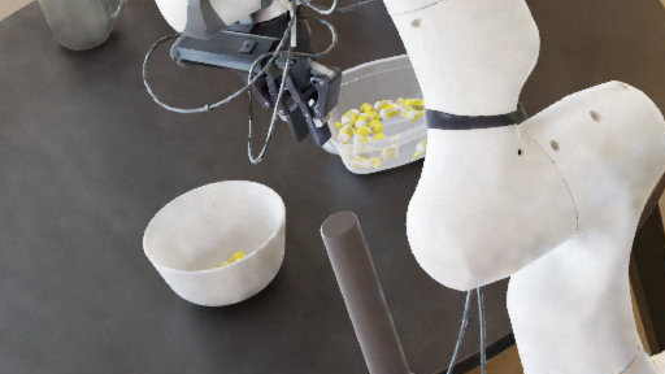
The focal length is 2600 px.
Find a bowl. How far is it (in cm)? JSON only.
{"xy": [212, 221], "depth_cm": 292.7}
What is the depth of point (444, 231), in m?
2.20
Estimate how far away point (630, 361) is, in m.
2.35
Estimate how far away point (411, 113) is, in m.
3.06
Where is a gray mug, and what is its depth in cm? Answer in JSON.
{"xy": [74, 12], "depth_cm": 331.5}
